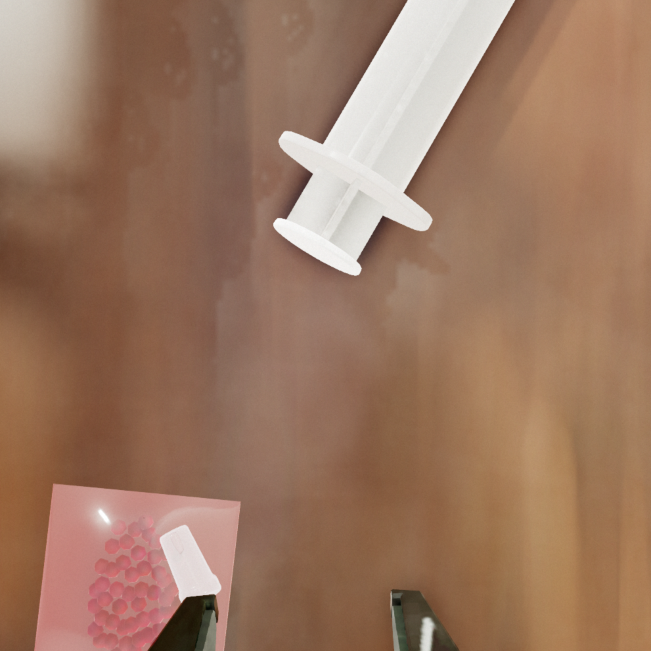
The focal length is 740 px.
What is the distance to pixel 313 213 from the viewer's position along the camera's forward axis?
14.5cm

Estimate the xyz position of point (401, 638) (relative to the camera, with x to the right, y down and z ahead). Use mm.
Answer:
(11, 45, 108)

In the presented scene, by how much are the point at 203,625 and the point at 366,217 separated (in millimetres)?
80

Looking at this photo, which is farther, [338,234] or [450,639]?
[338,234]

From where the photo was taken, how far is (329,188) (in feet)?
0.48

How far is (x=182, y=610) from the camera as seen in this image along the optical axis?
0.12 m

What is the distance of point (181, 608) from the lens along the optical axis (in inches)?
4.55

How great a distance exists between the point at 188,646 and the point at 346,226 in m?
0.08

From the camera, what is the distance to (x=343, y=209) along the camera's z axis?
0.14 m

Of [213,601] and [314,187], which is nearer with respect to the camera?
[213,601]

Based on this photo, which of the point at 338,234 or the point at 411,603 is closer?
the point at 411,603

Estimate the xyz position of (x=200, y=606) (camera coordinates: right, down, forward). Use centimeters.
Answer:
(-1.9, 4.4, 11.6)

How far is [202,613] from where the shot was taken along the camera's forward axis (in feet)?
0.38

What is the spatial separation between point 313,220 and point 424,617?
0.07 meters

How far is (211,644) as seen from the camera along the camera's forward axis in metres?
0.11

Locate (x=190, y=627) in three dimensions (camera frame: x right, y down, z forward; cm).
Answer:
(-2.0, 4.5, 11.1)

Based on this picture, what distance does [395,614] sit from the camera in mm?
114

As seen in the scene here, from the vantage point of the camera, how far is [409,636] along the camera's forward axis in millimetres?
107
